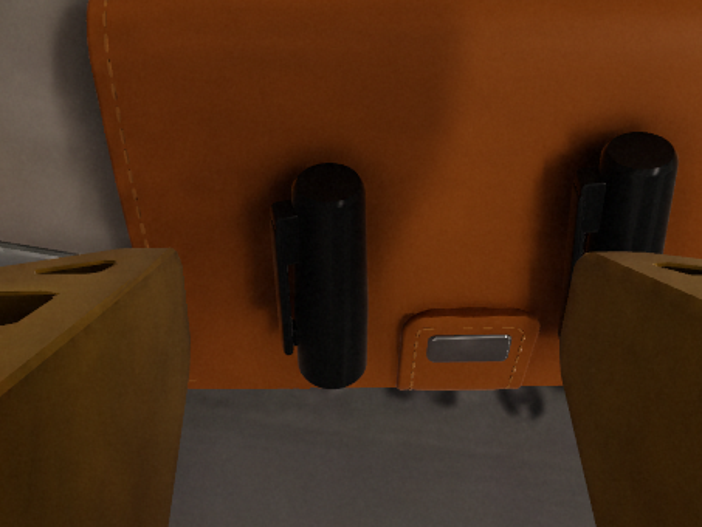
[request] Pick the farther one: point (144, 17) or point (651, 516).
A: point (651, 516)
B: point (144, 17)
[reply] B
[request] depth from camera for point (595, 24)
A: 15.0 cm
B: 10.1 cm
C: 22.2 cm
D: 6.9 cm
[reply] B
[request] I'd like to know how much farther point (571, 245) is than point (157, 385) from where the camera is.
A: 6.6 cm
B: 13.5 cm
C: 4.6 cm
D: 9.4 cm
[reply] C
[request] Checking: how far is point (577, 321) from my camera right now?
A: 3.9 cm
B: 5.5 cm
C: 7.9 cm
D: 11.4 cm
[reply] C
